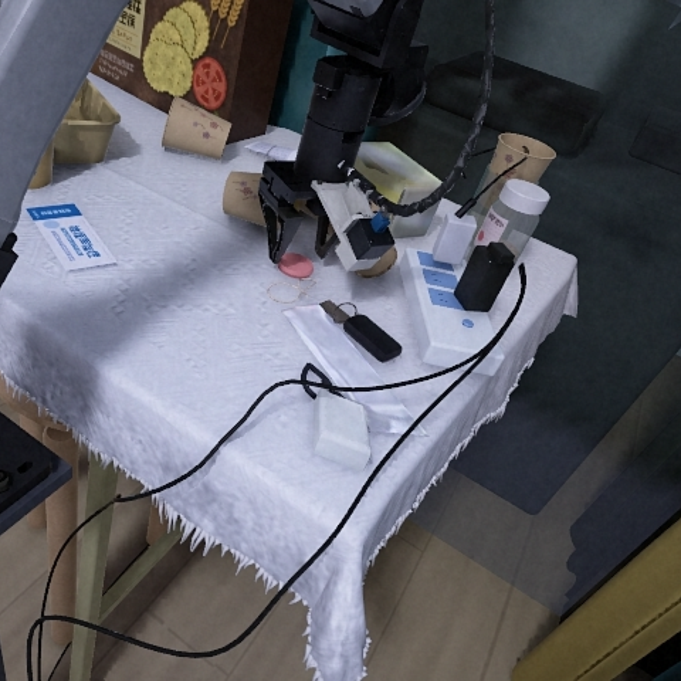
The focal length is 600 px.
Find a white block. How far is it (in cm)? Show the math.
Location: (345, 419)
Edges: (330, 459), (353, 401)
Size in the image = sqrt((353 - 330)^2 + (459 - 401)^2) = 62 px
Actual size ≈ 5.1 cm
Depth = focal length * actual size / size in the image = 600 * 5.1 / 62 = 49.4 cm
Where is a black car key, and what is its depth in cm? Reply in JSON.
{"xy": [375, 341], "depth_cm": 57.0}
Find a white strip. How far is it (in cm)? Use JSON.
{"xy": [344, 375], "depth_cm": 54.1}
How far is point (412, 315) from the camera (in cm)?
63.5
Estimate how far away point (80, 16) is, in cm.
30.1
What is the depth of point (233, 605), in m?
1.132
